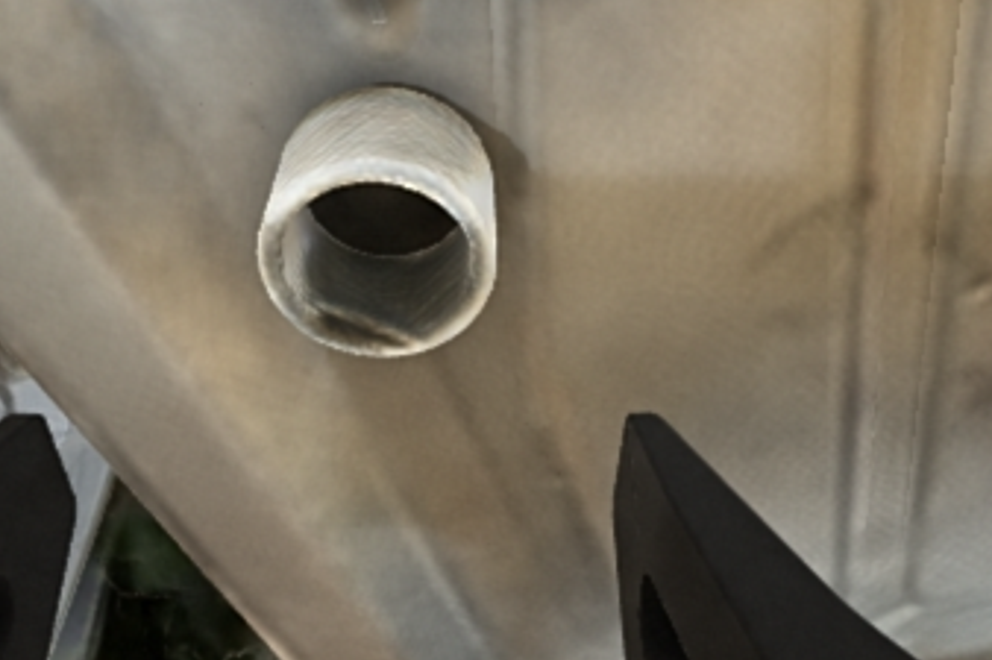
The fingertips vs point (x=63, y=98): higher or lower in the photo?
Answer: In the photo, the fingertips appear lower than point (x=63, y=98).
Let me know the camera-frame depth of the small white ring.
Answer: Roughly 127 millimetres.
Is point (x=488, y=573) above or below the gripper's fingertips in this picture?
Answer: Point (x=488, y=573) appears below the gripper's fingertips in the picture.
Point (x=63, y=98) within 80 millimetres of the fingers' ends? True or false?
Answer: True.
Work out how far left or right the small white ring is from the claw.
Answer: Looks like 6 millimetres right.
